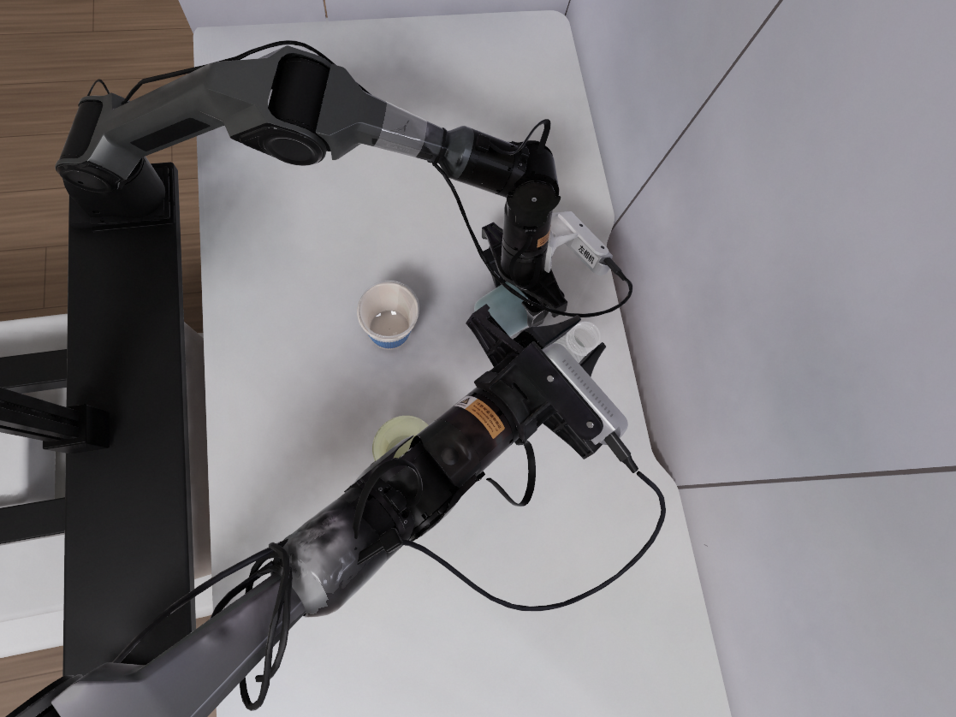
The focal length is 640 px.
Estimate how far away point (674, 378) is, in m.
0.859
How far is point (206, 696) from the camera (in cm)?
36.3
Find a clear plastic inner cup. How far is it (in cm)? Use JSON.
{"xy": [386, 314], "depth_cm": 89.8}
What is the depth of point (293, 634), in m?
0.769
